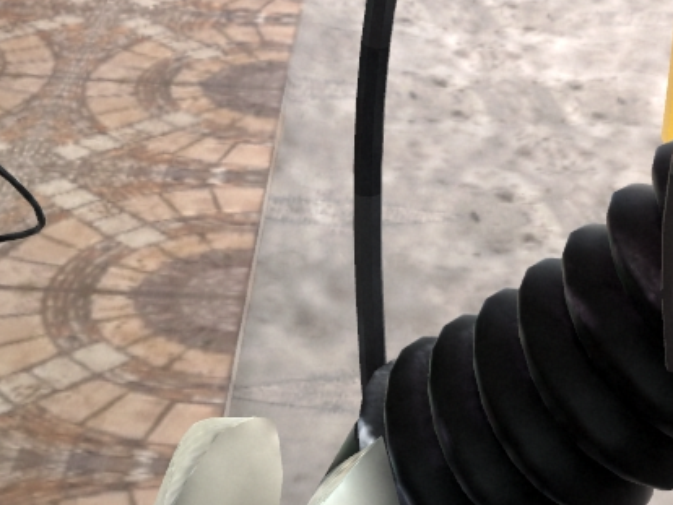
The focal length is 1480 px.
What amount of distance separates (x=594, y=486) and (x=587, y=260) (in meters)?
0.05

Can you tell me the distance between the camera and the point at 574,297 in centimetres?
28.7

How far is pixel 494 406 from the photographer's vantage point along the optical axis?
0.30 metres

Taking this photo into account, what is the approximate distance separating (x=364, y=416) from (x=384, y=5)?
8.9cm

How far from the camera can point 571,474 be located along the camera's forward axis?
0.30 metres

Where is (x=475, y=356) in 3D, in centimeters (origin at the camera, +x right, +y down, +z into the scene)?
(2.9, 2.1, 30.3)

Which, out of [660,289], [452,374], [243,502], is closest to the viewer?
[243,502]

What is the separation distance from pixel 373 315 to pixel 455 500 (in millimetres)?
55

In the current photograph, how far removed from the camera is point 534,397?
0.977 feet

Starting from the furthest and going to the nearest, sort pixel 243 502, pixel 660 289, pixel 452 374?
pixel 452 374, pixel 660 289, pixel 243 502

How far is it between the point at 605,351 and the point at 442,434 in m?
0.04

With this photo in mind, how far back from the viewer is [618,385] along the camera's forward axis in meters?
0.28

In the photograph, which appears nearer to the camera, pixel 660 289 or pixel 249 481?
pixel 249 481

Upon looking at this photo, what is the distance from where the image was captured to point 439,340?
31.9cm

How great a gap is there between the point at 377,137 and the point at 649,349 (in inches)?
3.26

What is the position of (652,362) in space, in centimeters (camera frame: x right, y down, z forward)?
(6.0, 2.1, 28.0)

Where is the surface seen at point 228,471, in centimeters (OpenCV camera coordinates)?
(-1.4, 2.9, 19.7)

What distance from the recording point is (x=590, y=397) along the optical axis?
11.34 inches

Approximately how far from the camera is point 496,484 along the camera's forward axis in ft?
0.99

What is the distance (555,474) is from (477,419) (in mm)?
21

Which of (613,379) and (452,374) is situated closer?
(613,379)

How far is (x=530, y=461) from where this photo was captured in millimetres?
294
